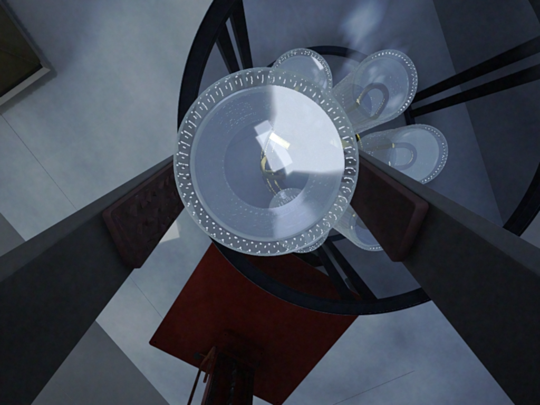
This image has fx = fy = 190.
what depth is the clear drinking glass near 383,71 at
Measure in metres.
0.203 metres
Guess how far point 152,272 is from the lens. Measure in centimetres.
91.8 centimetres
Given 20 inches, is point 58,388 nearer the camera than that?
No
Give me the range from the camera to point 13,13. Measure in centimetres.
69.9 centimetres
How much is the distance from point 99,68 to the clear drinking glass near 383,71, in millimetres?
1013 millimetres
